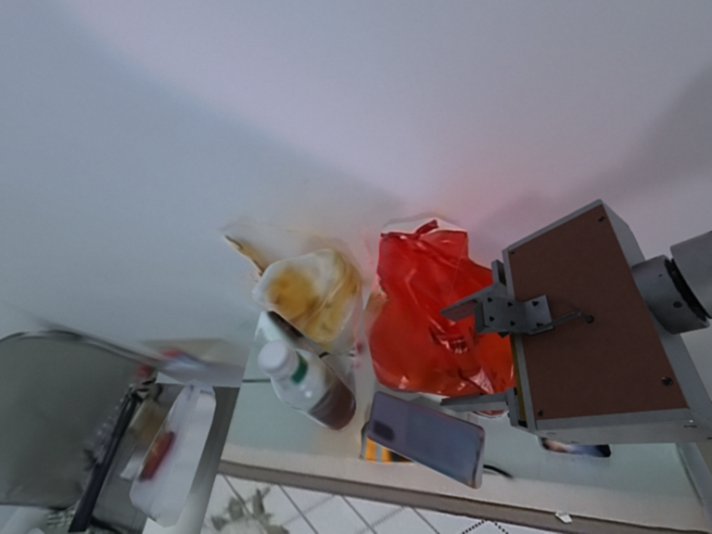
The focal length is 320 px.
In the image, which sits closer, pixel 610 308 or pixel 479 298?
pixel 610 308

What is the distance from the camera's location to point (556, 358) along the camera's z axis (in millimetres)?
214

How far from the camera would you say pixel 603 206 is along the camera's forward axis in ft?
0.767

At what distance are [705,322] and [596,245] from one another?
0.227 feet

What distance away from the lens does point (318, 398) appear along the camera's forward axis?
17.02 inches

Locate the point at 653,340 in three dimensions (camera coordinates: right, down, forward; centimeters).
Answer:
(16.1, 4.0, 17.6)

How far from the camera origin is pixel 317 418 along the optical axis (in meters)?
0.481

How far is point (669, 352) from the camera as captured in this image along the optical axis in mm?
174

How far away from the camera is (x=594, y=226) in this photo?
9.11 inches

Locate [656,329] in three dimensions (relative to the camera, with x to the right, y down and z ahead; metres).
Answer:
(0.165, 0.034, 0.178)

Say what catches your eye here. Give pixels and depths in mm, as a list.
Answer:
- plastic bottle [322, 393]: 434 mm

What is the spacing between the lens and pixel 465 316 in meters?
0.339

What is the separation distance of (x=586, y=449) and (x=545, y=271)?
1.168ft

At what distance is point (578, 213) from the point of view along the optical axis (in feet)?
0.810

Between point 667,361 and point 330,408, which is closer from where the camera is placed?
point 667,361

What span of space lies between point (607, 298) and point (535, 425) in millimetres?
92

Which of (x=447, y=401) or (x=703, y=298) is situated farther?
(x=447, y=401)

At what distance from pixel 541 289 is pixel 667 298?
72 mm
